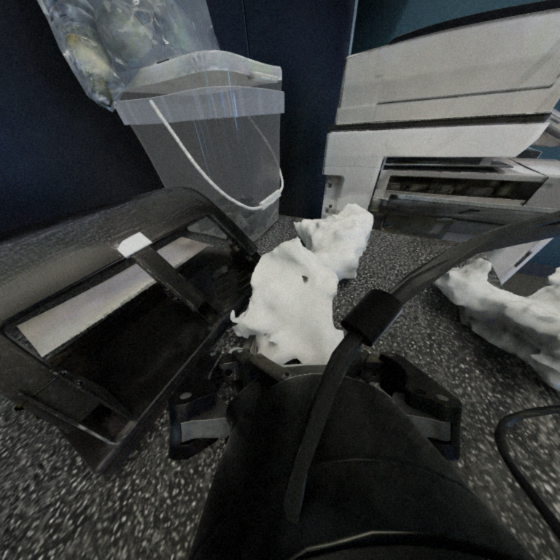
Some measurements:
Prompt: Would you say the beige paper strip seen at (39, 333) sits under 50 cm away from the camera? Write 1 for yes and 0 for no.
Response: 1

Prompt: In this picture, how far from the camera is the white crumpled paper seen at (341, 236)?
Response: 24.8 cm

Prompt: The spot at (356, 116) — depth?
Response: 52.4 cm

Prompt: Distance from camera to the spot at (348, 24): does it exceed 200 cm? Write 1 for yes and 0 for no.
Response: 0

